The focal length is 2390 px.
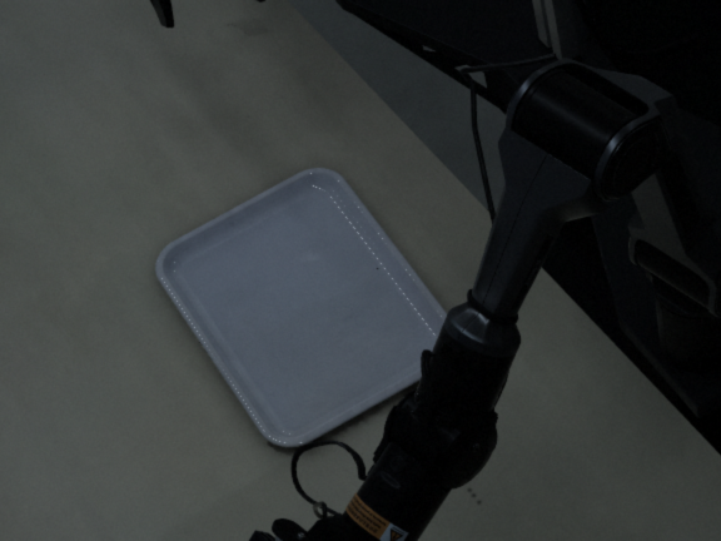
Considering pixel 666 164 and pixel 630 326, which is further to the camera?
pixel 630 326

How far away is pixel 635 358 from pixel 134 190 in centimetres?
56.7

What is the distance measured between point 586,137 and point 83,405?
2.177ft

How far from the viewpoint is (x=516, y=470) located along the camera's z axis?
2.021m

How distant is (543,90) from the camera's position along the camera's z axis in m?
1.669

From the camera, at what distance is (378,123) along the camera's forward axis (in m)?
2.264

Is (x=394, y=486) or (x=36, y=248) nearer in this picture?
(x=394, y=486)

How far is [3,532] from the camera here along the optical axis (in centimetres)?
206.4

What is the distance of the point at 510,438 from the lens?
204.0 centimetres

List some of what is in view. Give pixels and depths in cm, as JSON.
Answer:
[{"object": "white tray", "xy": [342, 284], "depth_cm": 215.8}]

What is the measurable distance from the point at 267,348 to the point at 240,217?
0.148 metres

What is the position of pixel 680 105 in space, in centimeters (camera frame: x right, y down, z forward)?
(29.3, -15.1, 219.6)

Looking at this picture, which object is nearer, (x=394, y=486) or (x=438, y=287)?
(x=394, y=486)

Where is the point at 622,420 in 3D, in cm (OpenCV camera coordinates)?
(22.3, 12.7, 203.3)

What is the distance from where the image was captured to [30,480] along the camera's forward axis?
209.1 centimetres

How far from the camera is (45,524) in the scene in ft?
6.766

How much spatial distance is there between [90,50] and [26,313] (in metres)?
0.315

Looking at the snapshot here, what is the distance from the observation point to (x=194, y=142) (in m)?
2.286
